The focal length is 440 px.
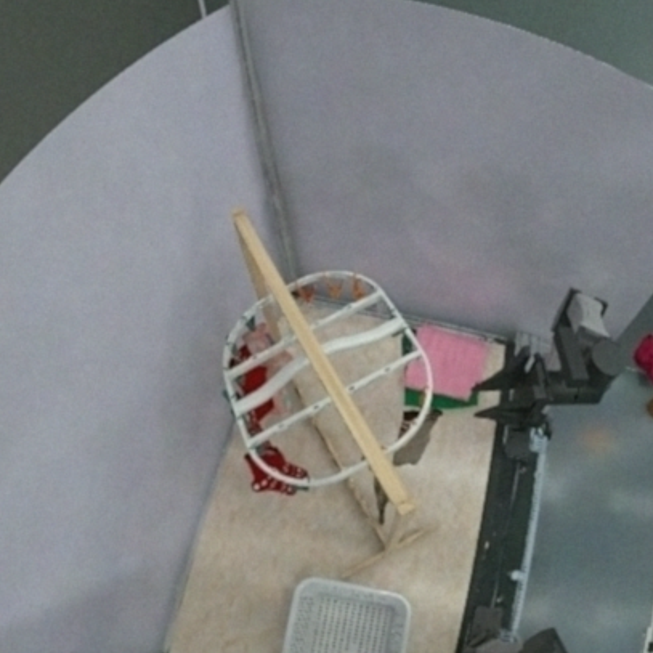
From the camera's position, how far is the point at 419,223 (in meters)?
1.076

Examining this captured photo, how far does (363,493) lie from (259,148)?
90.0 centimetres

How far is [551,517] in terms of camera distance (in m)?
0.945

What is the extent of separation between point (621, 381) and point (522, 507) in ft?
1.813

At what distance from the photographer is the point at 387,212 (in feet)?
3.554

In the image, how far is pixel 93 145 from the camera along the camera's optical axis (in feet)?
1.769

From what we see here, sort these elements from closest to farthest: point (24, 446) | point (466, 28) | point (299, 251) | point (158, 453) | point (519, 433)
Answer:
1. point (24, 446)
2. point (466, 28)
3. point (158, 453)
4. point (519, 433)
5. point (299, 251)

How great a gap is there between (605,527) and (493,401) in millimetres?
486

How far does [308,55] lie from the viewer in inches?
30.76

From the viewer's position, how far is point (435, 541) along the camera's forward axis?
0.960 meters

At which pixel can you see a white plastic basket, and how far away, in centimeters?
(315, 586), 86.8 centimeters

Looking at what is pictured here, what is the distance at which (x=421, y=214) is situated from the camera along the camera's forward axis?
1.048 meters

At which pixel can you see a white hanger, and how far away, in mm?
(235, 401), 753 mm

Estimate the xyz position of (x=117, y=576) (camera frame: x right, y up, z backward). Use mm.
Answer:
(-447, -481, -718)

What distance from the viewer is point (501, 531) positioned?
94.8cm

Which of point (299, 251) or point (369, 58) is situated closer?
point (369, 58)

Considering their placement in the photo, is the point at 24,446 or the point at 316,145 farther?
the point at 316,145

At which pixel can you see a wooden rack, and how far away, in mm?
(373, 448), 515 mm

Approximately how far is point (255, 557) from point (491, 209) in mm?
1033

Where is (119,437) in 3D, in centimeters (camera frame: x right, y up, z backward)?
(-38.5, -18.6, -72.3)
